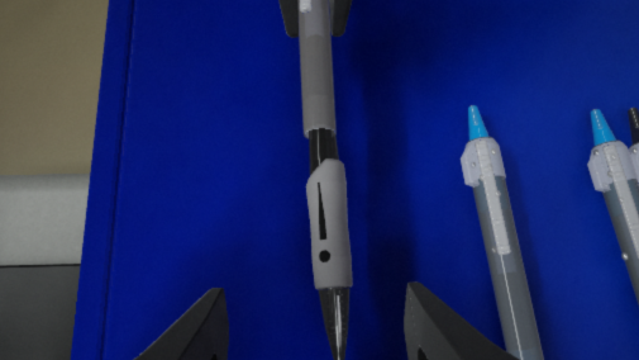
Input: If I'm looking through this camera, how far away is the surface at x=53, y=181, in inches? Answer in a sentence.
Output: The camera is separated from the surface at x=53, y=181 by 27.3 in.
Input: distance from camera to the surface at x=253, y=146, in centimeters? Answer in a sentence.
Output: Looking through the camera, the surface at x=253, y=146 is about 17.1 cm away.
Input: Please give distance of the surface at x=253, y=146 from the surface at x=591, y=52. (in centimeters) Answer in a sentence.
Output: The vector from the surface at x=253, y=146 to the surface at x=591, y=52 has a length of 13.1 cm.
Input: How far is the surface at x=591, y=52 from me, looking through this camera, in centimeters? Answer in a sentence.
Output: Looking through the camera, the surface at x=591, y=52 is about 18.5 cm away.
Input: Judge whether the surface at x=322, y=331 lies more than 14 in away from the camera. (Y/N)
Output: N
